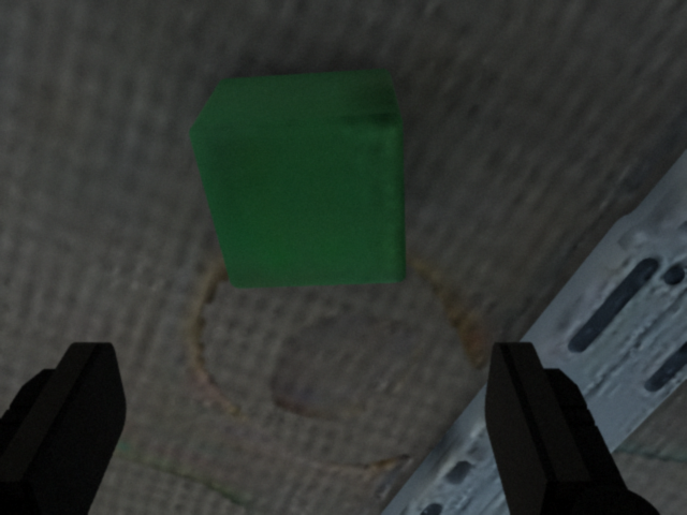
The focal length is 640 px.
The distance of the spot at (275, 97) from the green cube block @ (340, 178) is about 0.034 m.
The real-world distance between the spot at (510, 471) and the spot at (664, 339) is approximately 0.162 m.
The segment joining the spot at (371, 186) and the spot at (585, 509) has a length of 0.106 m.
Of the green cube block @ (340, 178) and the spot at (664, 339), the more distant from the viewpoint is the spot at (664, 339).
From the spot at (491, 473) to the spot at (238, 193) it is 0.183 m.
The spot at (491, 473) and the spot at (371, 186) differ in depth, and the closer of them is the spot at (371, 186).
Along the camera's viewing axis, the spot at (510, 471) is 0.116 m out.
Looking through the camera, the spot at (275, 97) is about 0.188 m away.
